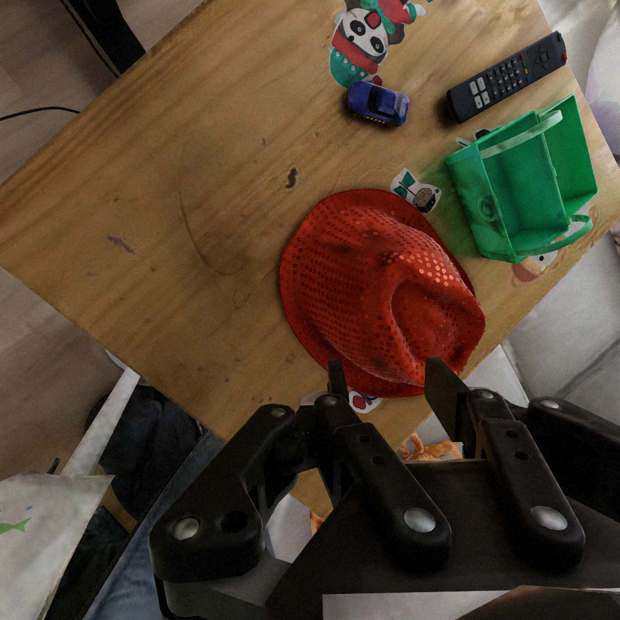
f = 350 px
- Can you tell how far the red hat @ (x=418, y=297) is from the camera? A rough figure will do. Use a full sentence.
- The estimated depth of the red hat @ (x=418, y=297) from the camera is 13 inches.
- In terms of distance to the camera, which is greater: the spot at (x=288, y=555) or the black remote control @ (x=461, y=110)? Use a full sentence.
- Seen from the camera, of the spot at (x=288, y=555) and the black remote control @ (x=461, y=110) the further one is the spot at (x=288, y=555).
- Determine whether the spot at (x=354, y=570) or the green box @ (x=507, y=182) is closer to the camera. Use a full sentence.
- Of the green box @ (x=507, y=182) and the spot at (x=354, y=570), the one nearer the lens is the spot at (x=354, y=570).
- How far away does the spot at (x=502, y=308) sit from the point where this was shot? A rough figure will do. Use a full sentence.
- The z-distance from the camera to the spot at (x=502, y=308) is 18 inches.
- Which sits further from the lens, the spot at (x=335, y=382) or the coat stand @ (x=88, y=446)? Use a full sentence.
- In this photo, of the coat stand @ (x=88, y=446) and the spot at (x=335, y=382), the more distant one is the coat stand @ (x=88, y=446).
- Length of the straight line joining the red hat @ (x=418, y=297) and the coat stand @ (x=88, y=446)? A rough figure will do. Use a full sentence.
- Going straight from the red hat @ (x=418, y=297) to the coat stand @ (x=88, y=446) covers 21 inches.
- Which has the larger distance to the camera, the spot at (x=128, y=222) or the spot at (x=528, y=366)? Use a full sentence.
- Comparing the spot at (x=128, y=222) with the spot at (x=528, y=366), the object at greater depth is the spot at (x=528, y=366).
- How far back from the lens is the spot at (x=69, y=395)? A rough figure will do. Use a full sentence.
- In this image, the depth of the spot at (x=69, y=395) is roughly 48 inches.
